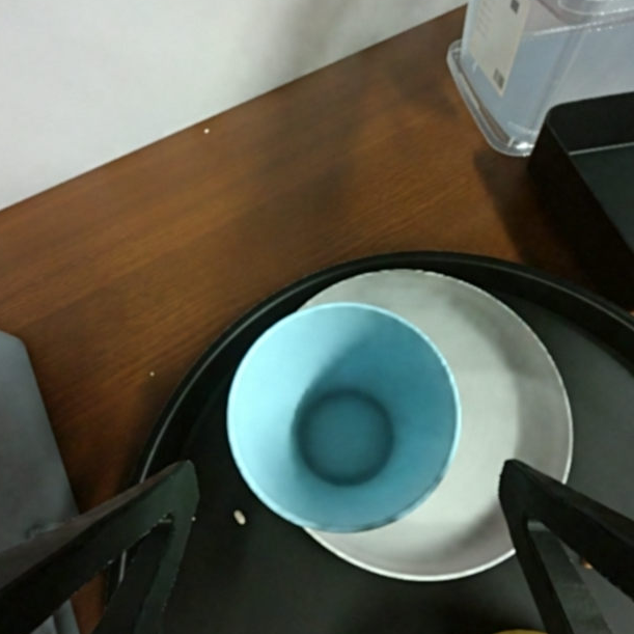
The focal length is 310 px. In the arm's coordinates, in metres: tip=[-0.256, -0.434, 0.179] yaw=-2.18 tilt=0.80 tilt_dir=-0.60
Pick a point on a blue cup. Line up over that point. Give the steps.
Blue cup: at (327, 451)
Where the gripper would land: (347, 480)
Gap right in the picture ~ -0.011 m
Gap up in the picture ~ 0.016 m
Picture right, in the arm's axes = (cos(yaw), sin(yaw)) = (cos(-2.18), sin(-2.18)) = (-0.572, -0.820)
Picture up, in the arm's axes = (-sin(yaw), cos(yaw)) = (0.820, -0.572)
Move = gap right * picture right + gap up * picture up = -0.011 * (-0.572, -0.820) + 0.016 * (0.820, -0.572) = (0.019, 0.000) m
Target = tip + move = (-0.256, -0.434) + (0.019, 0.000) = (-0.237, -0.434) m
Distance to move = sqrt(0.019**2 + 0.000**2) = 0.019 m
Lined up to begin with (within 0.02 m)? 0.019 < 0.02, so yes
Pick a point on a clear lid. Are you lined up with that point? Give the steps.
Clear lid: at (475, 108)
Where the gripper would land: (347, 480)
Gap right in the picture ~ 0.136 m
Gap up in the picture ~ 0.351 m
Picture right, in the arm's axes = (cos(yaw), sin(yaw)) = (cos(-2.18), sin(-2.18)) = (-0.572, -0.820)
Picture up, in the arm's axes = (-sin(yaw), cos(yaw)) = (0.820, -0.572)
Move = gap right * picture right + gap up * picture up = 0.136 * (-0.572, -0.820) + 0.351 * (0.820, -0.572) = (0.210, -0.312) m
Target = tip + move = (-0.256, -0.434) + (0.210, -0.312) = (-0.046, -0.746) m
Distance to move = sqrt(0.210**2 + (-0.312)**2) = 0.376 m
Lined up (within 0.02 m)? 0.376 >= 0.02, so no
